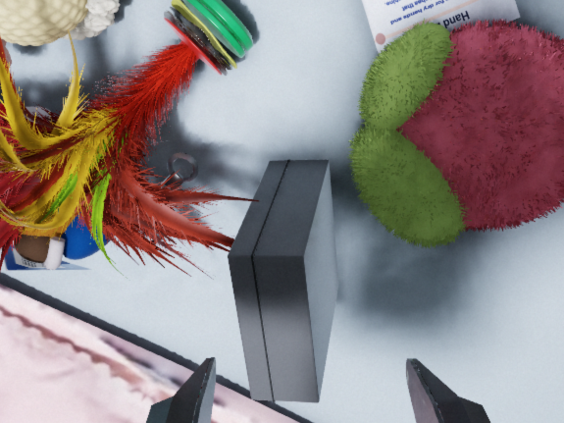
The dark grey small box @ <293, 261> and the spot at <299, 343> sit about 37 millimeters from each other.
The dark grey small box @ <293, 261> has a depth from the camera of 236 millimeters.
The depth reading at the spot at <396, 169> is 259 millimeters.
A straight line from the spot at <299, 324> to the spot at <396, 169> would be 70 millimeters long.
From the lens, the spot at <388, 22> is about 257 millimeters away.
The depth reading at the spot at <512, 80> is 241 millimeters.
